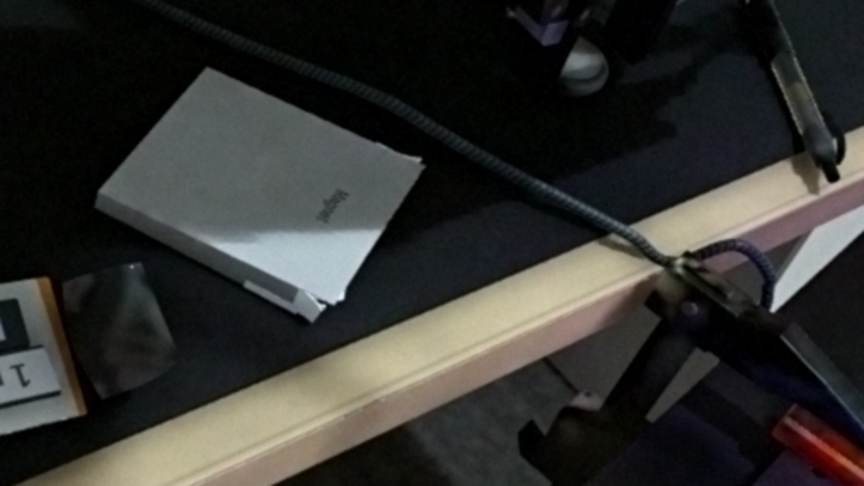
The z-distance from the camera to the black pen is 28.1 inches.
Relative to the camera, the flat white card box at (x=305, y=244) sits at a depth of 22.7 inches.
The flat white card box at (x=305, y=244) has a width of 3.5 inches.
